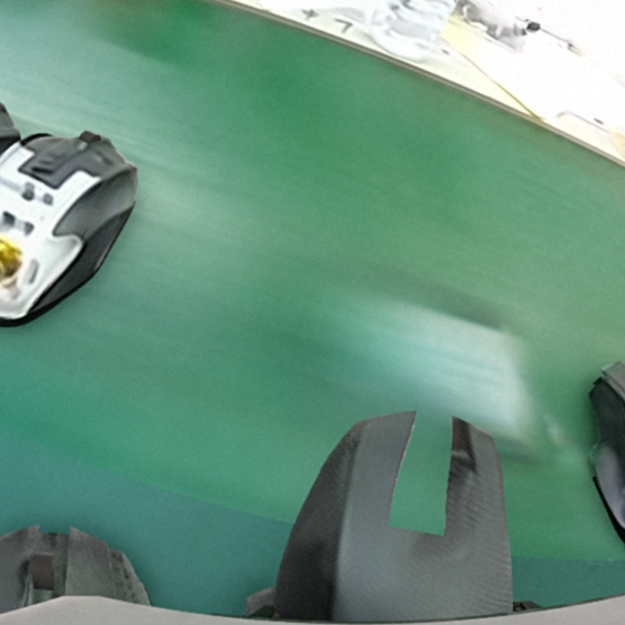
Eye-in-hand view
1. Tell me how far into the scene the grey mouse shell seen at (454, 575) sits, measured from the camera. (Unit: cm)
11.4 cm.
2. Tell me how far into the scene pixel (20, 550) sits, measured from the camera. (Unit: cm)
15.5 cm.
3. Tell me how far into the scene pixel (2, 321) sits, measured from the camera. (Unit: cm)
21.7 cm.
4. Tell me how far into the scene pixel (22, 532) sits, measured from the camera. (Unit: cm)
16.4 cm.
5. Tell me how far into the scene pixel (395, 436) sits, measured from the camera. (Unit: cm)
15.4 cm.
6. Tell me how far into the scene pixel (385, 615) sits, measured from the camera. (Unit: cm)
11.0 cm.
